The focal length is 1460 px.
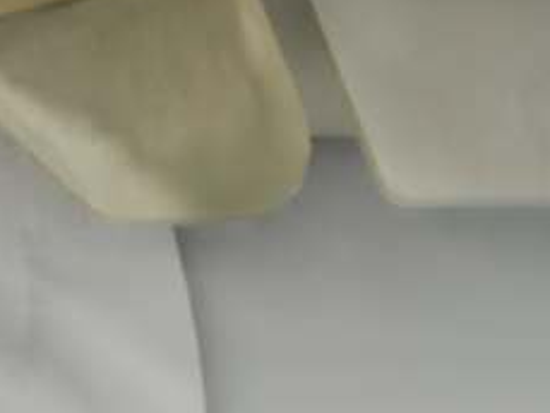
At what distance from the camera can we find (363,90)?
173 millimetres

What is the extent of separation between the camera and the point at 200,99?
0.170m

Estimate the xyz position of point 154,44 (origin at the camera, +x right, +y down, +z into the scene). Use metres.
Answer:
(-0.014, -0.019, 0.171)

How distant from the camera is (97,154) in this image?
17.4 cm

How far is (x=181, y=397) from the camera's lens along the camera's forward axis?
7.71 inches

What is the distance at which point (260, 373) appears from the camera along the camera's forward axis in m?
0.203

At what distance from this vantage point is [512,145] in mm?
180

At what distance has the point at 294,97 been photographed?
0.169m

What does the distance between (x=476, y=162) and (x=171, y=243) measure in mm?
48

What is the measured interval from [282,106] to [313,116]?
0.146 feet

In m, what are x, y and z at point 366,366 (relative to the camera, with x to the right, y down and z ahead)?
(0.013, 0.023, 0.208)

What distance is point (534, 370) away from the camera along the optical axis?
0.215 m

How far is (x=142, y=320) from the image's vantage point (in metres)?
0.199

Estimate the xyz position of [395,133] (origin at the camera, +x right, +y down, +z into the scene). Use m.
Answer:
(0.014, -0.009, 0.175)
